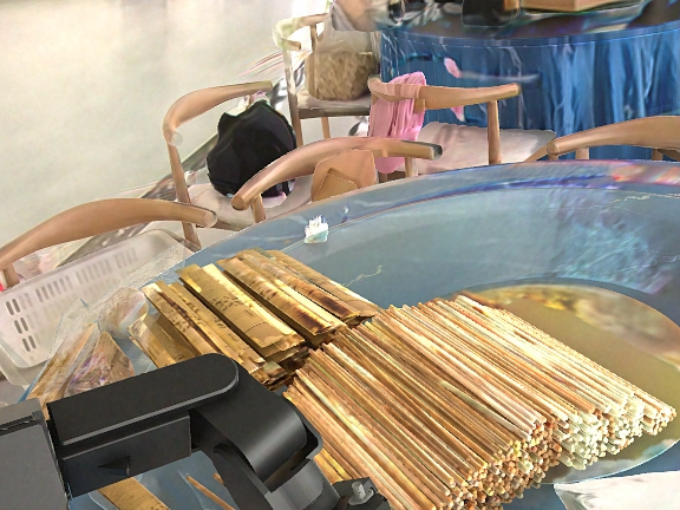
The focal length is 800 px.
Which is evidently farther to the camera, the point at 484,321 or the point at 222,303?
the point at 222,303

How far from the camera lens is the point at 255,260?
1202 millimetres

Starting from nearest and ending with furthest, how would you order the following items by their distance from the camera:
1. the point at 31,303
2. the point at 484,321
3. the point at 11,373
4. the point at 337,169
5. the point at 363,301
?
the point at 484,321 → the point at 363,301 → the point at 11,373 → the point at 31,303 → the point at 337,169

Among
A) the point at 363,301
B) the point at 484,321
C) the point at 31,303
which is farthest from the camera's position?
the point at 31,303

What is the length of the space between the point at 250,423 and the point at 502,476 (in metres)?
0.254

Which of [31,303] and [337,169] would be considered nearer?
[31,303]

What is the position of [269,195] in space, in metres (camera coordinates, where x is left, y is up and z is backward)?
(0.194, 0.165, -2.227)

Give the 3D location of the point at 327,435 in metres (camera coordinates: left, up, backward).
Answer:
(0.013, -0.190, -0.845)

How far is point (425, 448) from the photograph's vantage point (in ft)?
2.487

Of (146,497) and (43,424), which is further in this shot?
(146,497)

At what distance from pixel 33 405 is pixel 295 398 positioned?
335 millimetres

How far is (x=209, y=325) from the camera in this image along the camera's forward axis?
104.0cm

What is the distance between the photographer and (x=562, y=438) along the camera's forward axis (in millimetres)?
775

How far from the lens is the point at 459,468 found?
72.9 cm

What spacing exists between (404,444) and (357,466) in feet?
0.178

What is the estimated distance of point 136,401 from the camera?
0.641m

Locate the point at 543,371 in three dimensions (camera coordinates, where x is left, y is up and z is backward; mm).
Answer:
(-217, -124, -848)

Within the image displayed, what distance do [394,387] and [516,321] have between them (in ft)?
0.783

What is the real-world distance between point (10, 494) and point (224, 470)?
161mm

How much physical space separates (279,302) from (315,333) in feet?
0.318

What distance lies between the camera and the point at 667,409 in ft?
2.699

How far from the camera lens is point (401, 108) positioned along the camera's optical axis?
7.297ft

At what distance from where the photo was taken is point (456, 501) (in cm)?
72.9
